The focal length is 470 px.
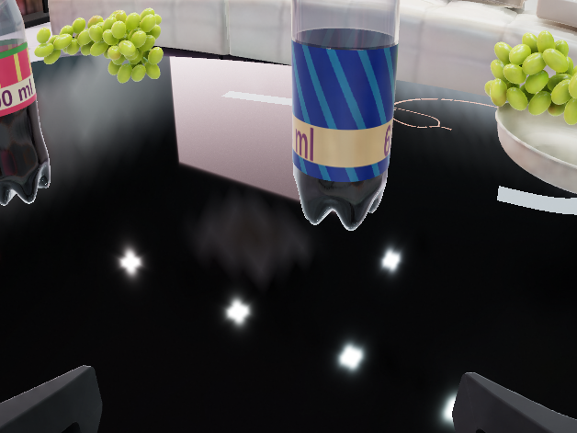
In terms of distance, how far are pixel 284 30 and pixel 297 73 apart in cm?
156.9

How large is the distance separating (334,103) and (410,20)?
1.365 meters

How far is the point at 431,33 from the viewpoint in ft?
4.651

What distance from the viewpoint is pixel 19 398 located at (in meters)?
0.077

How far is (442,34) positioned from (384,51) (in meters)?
1.333

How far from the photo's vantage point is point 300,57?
0.836 ft

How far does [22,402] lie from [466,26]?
155.5 cm

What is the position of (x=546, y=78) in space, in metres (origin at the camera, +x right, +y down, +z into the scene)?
(0.271, -0.140, 0.431)

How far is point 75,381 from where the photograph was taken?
93mm

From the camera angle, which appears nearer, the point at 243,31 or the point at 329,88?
the point at 329,88

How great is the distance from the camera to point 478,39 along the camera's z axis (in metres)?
1.349

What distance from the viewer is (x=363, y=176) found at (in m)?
0.282

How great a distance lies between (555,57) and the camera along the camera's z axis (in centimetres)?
41.1

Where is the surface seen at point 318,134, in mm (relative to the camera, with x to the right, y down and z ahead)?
(17, -47, 271)

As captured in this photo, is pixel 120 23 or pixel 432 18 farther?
pixel 432 18

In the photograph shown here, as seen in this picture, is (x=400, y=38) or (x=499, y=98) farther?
(x=400, y=38)

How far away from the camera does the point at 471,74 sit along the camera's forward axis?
141.5 cm

